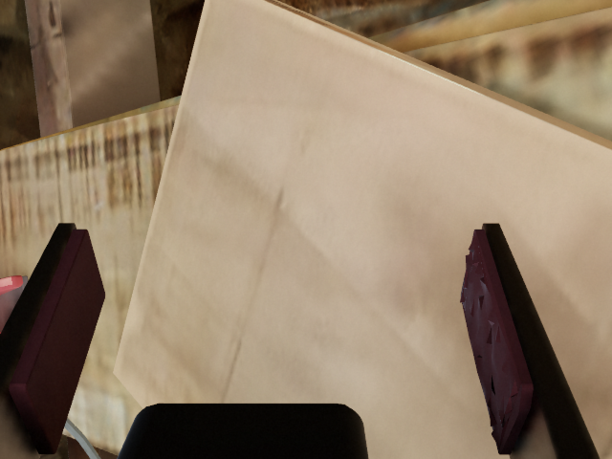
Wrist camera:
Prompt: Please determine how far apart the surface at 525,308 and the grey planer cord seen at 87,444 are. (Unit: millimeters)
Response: ~318 mm

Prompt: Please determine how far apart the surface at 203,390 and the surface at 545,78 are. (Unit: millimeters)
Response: ~193 mm

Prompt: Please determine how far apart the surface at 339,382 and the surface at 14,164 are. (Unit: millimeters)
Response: ~317 mm

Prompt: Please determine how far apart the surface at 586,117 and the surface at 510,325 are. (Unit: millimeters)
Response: ~98 mm

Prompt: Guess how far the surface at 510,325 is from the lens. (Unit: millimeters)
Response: ~125 mm

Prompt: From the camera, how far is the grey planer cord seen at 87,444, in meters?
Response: ~0.378 m

